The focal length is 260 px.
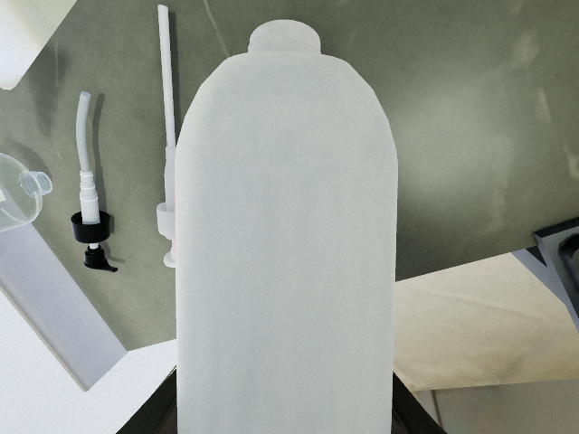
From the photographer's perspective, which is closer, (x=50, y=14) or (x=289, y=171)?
(x=289, y=171)

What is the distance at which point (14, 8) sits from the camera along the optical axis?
283 mm

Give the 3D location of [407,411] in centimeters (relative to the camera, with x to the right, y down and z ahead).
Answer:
(2.8, 4.6, 6.0)

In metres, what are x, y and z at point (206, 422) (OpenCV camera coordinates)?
(-0.013, 0.033, 0.041)

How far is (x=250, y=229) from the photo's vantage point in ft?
0.12

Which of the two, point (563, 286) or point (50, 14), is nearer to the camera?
point (563, 286)

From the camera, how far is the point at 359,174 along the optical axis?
3.9 centimetres

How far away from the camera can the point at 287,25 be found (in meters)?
0.07

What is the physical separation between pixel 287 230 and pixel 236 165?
12 mm

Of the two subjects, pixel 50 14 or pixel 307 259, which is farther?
pixel 50 14

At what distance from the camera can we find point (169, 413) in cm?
6.0

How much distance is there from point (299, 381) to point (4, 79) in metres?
0.40

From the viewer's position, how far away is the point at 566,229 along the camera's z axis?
0.485 feet

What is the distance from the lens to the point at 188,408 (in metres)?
0.04

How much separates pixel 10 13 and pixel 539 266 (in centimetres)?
61.1

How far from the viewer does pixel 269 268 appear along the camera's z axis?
3.8cm

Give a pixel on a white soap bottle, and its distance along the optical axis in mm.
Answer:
[321, 294], 38 mm
